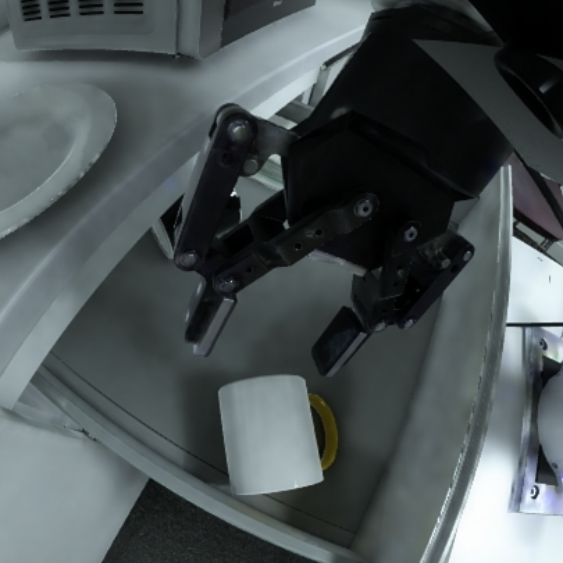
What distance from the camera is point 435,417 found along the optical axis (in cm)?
28.6

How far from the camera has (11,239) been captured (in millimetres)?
170

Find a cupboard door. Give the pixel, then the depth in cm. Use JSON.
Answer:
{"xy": [13, 517], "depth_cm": 20.5}

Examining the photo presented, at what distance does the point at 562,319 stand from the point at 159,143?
0.58 m

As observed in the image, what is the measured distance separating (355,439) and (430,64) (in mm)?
344

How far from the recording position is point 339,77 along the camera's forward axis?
105 mm

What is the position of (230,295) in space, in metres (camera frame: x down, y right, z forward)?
(0.005, -0.020, 0.133)

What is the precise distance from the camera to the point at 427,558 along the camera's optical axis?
0.17 m

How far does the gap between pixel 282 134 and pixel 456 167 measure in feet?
0.19

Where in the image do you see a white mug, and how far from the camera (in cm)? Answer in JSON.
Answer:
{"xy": [264, 426], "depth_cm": 25.2}

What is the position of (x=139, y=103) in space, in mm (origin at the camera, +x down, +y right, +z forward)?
(-155, -123, 252)

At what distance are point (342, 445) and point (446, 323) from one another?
19.6cm

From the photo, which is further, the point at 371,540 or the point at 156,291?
the point at 156,291

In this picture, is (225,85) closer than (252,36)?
Yes

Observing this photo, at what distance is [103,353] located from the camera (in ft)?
1.10

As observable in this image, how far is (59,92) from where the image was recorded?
22.6 centimetres

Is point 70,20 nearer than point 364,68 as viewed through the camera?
No

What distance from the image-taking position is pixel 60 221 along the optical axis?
182 millimetres

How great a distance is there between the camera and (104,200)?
197 mm
